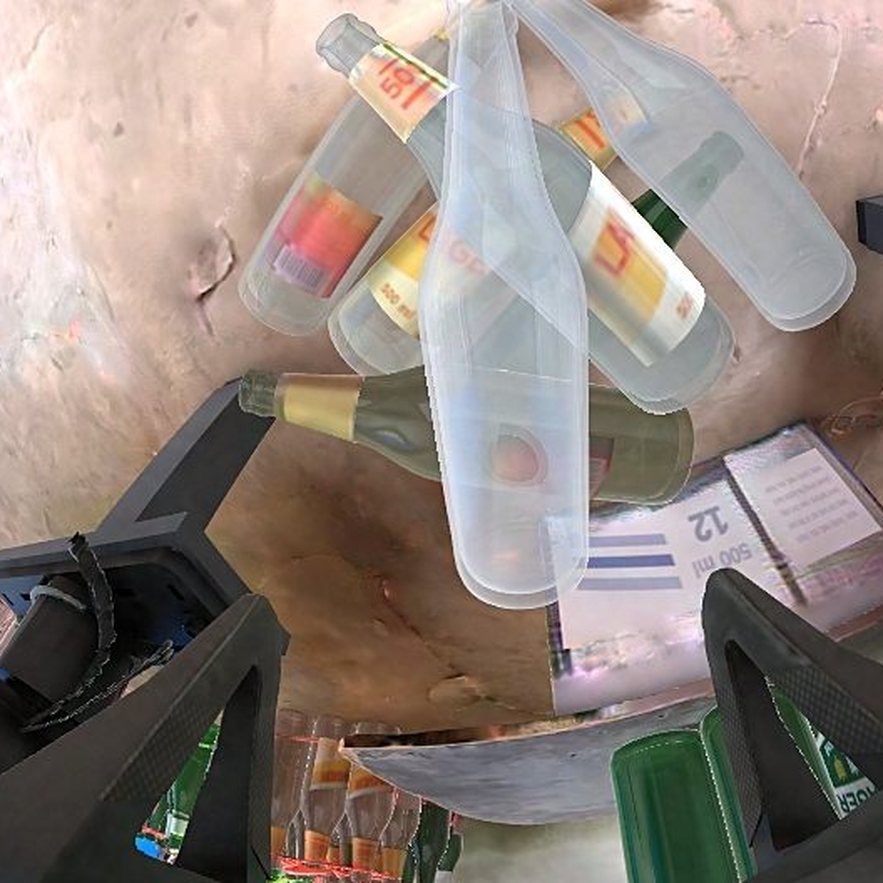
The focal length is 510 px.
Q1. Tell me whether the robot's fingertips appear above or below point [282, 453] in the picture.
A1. below

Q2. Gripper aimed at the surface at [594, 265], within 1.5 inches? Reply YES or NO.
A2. NO

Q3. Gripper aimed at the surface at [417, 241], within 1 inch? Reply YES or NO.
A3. NO

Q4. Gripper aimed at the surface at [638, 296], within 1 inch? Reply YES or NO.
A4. NO

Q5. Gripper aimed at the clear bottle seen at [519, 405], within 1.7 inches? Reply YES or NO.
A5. YES

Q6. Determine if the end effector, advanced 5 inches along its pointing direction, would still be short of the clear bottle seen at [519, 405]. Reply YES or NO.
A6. NO

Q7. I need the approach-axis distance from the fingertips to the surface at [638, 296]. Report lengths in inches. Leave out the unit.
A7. 6.1

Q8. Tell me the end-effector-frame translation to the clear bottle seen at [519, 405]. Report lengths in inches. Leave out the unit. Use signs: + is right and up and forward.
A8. [0.6, -0.4, 3.9]

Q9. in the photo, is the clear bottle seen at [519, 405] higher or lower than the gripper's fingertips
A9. higher

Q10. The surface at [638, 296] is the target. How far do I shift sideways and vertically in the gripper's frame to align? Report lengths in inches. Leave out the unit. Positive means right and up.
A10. [3.0, 0.5]

